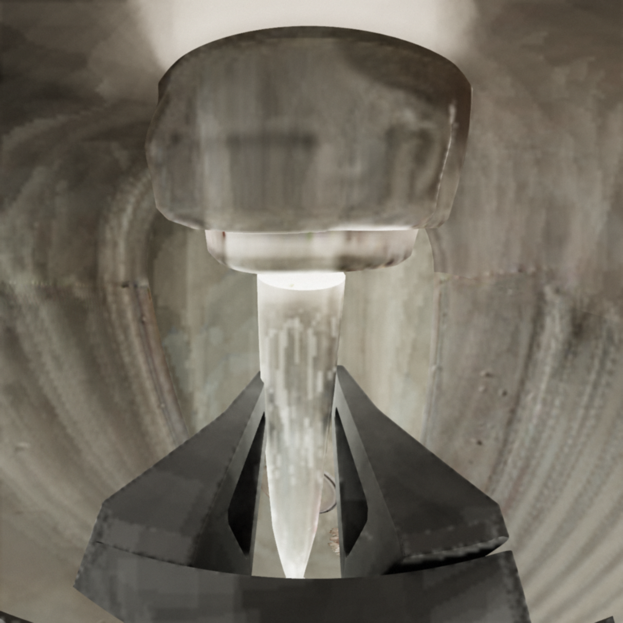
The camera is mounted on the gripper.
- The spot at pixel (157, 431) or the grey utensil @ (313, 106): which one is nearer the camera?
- The grey utensil @ (313, 106)
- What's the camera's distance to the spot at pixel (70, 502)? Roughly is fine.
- Around 0.13 m
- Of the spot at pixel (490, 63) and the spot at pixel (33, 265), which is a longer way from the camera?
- The spot at pixel (33, 265)
